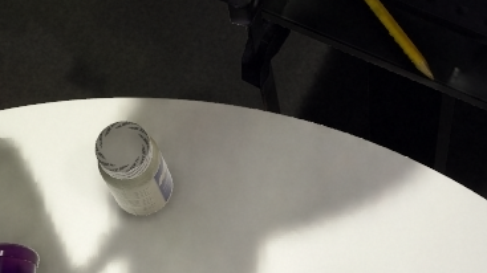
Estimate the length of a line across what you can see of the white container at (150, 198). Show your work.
Real size ≈ 4.5 cm
Opposite edges: (112, 193), (167, 165)
Size in the image = √((167 − 112)² + (193 − 165)²) = 62 px
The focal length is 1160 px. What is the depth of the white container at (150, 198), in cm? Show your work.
Distance = focal length × real size / size in the image = 1160 × 4.5 / 62 = 84.2 cm
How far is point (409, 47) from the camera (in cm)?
88.5
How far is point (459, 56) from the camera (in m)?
0.903
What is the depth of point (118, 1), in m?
1.767
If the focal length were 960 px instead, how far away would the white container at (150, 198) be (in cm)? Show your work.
Distance = focal length × real size / size in the image = 960 × 4.5 / 62 = 69.7 cm
